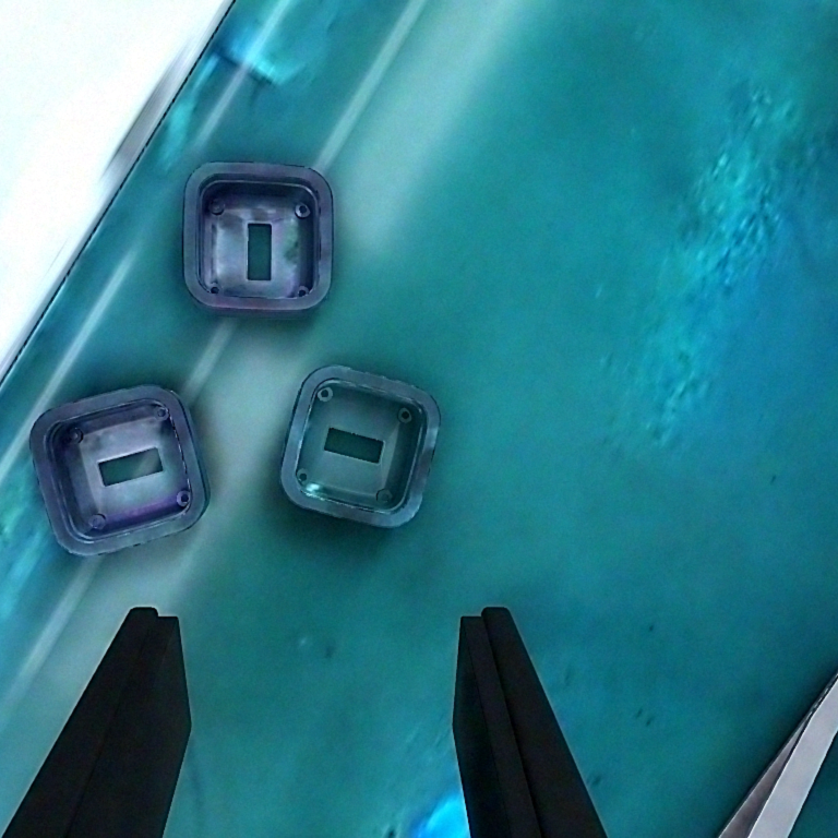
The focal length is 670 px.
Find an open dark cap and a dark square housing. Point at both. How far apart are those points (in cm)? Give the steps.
Open dark cap: pixel (211, 195), depth ≈ 14.8 cm
Dark square housing: pixel (393, 422), depth ≈ 15.6 cm
Gap in the image plane ≈ 6.4 cm
Depth gap = 15.6 - 14.8 = 0.8 cm
Distance = √(gap in the image plane² + depth gap²) = √(6.4² + 0.8²) = 6.4 cm
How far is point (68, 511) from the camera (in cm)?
13.7
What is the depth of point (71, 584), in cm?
14.9
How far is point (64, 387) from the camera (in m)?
0.14
